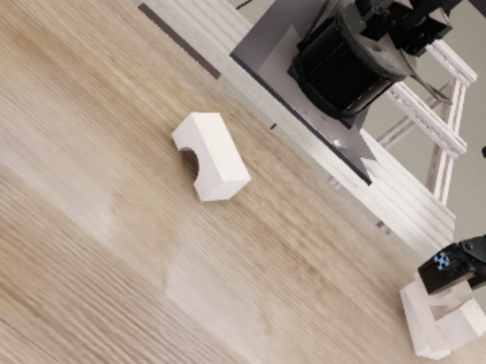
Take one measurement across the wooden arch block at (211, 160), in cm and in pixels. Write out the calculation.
Actual size ≈ 7.3 cm
Opposite edges: (190, 113), (229, 198)
Size in the image = √((229 - 190)² + (198 - 113)²) = 94 px
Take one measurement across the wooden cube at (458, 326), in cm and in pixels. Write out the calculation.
Actual size ≈ 3.9 cm
Opposite edges: (444, 336), (482, 311)
Size in the image = √((482 - 444)² + (336 - 311)²) = 45 px
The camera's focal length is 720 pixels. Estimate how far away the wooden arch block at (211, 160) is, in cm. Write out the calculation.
Distance = focal length × actual size / size in the image = 720 × 7.3 / 94 = 55.9 cm
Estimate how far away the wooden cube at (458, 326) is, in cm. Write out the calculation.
Distance = focal length × actual size / size in the image = 720 × 3.9 / 45 = 62.4 cm
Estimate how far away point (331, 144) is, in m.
0.697
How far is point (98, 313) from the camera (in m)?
0.436
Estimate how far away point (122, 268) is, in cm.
46.7
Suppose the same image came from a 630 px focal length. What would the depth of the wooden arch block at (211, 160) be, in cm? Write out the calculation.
Distance = focal length × actual size / size in the image = 630 × 7.3 / 94 = 48.9 cm
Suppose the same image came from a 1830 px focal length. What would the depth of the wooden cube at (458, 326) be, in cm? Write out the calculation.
Distance = focal length × actual size / size in the image = 1830 × 3.9 / 45 = 158.6 cm
